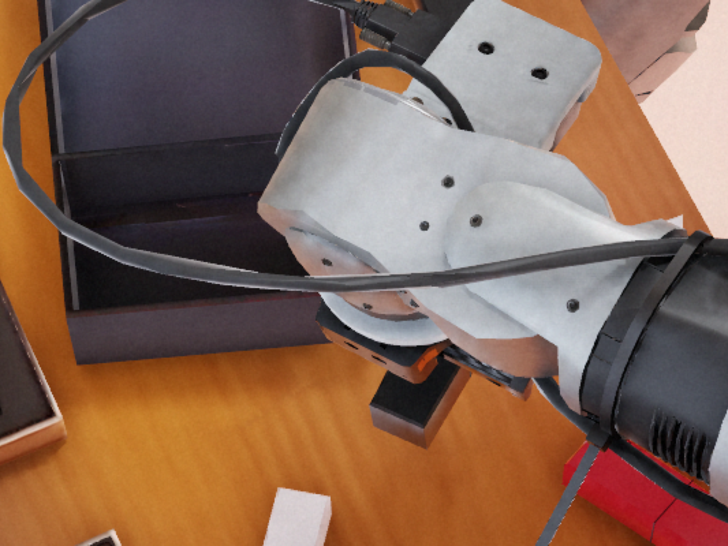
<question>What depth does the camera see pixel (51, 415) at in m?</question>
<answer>1.21 m</answer>
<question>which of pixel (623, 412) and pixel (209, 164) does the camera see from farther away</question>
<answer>pixel (209, 164)</answer>
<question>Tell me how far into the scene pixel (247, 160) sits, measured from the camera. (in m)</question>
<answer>1.24 m</answer>
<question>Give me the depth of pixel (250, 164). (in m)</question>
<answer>1.24 m</answer>
